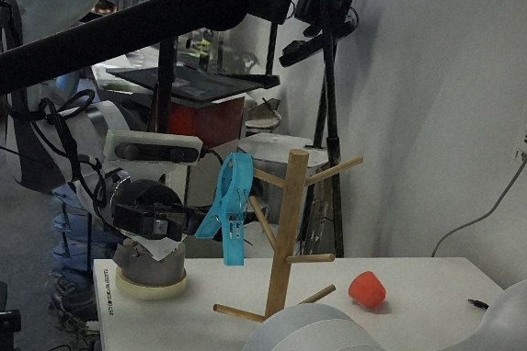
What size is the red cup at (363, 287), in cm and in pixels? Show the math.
Actual size: about 6.1 cm
Edges: (355, 278), (379, 303)
Size in pixels = sqrt((379 - 355)^2 + (303 - 278)^2) = 35 px
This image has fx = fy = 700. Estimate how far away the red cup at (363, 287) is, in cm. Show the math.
Depth = focal length * actual size / size in pixels = 700 * 6.1 / 35 = 122.0 cm
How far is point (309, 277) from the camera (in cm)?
128.2
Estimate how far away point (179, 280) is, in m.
1.150
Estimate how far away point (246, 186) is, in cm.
75.2
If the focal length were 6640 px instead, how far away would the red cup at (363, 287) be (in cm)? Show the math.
Depth = focal length * actual size / size in pixels = 6640 * 6.1 / 35 = 1157.3 cm
